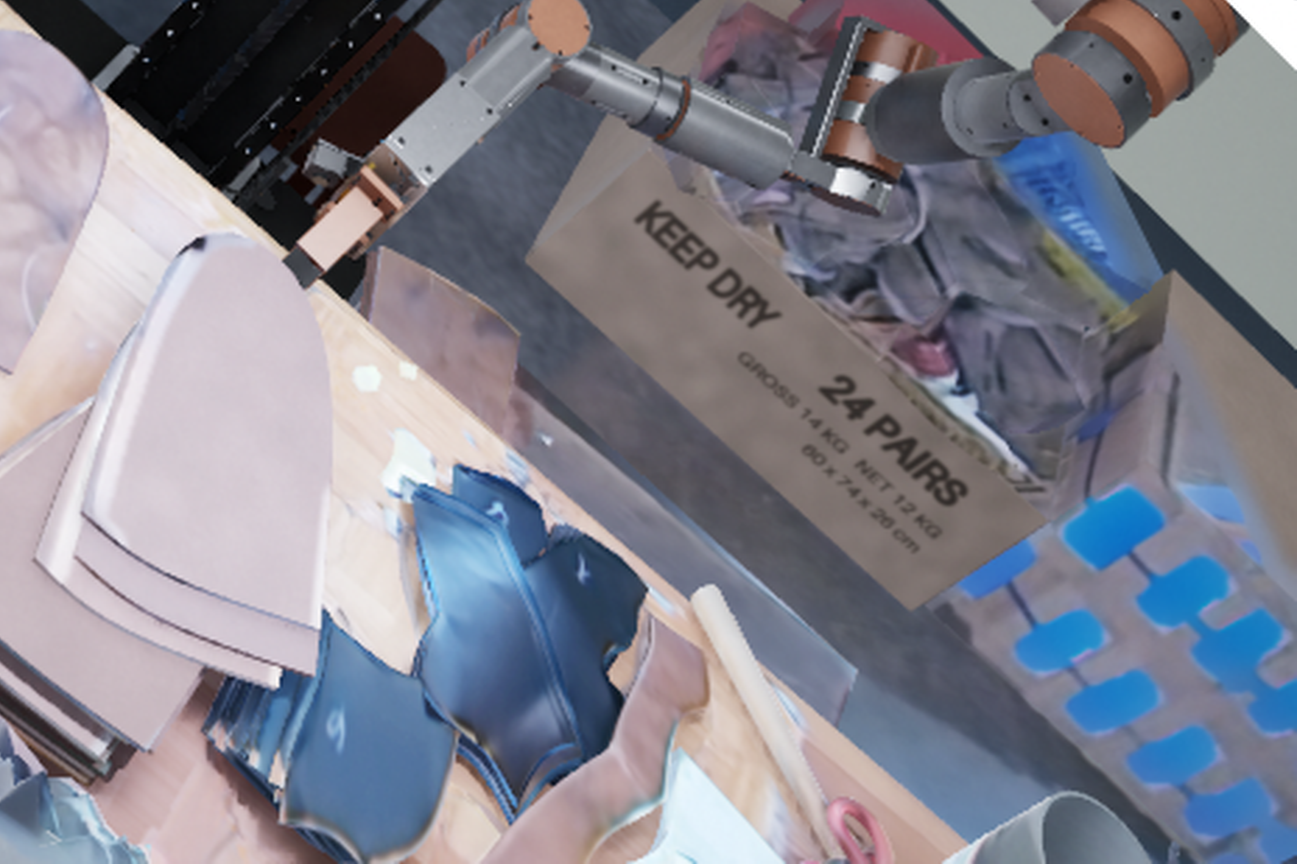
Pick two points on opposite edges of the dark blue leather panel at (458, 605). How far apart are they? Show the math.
Real size ≈ 20.8 cm
Endpoints: (414, 495), (528, 778)
Size in the image = √((528 − 414)² + (778 − 495)²) = 305 px
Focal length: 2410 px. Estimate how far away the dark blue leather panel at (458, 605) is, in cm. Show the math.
Distance from the camera = focal length × real size ÷ size in the image = 2410 × 20.8 ÷ 305 = 164.4 cm
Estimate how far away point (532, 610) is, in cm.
163.7
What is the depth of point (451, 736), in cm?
152.8
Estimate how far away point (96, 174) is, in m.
1.64
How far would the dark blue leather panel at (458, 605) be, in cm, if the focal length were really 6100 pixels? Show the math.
Distance from the camera = focal length × real size ÷ size in the image = 6100 × 20.8 ÷ 305 = 416.0 cm
